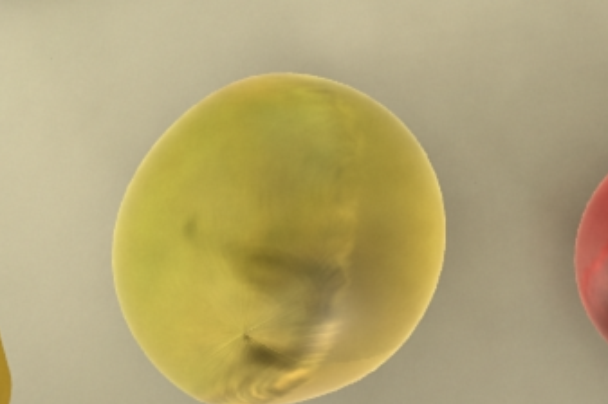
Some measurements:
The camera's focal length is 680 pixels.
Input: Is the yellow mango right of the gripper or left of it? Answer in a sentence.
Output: I'd say left.
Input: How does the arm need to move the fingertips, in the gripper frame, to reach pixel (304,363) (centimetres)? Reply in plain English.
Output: Roughly 1.4 centimetres to the left, 4.5 centimetres down and 4.3 centimetres forward.
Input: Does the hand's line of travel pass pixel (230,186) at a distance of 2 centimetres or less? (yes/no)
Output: no
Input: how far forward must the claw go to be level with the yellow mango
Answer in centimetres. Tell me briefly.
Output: Roughly 5.0 centimetres ahead of the tips.
